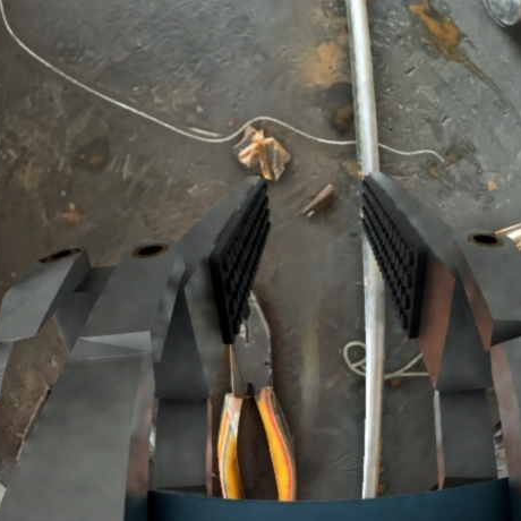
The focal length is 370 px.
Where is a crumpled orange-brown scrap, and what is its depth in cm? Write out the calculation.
Location: (255, 156)
Endpoints: (242, 139), (285, 167)
Span in the image = √((285 - 242)² + (167 - 139)²) = 51 px
Physical span ≈ 3.2 cm
Distance = focal length · physical span / span in the image = 370 · 3.2 / 51 = 23.2 cm
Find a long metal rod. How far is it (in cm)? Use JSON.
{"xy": [363, 104], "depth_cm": 22.8}
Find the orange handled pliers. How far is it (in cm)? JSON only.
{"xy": [247, 364], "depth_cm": 23.3}
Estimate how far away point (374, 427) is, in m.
0.26
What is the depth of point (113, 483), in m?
0.02
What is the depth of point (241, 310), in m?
0.08
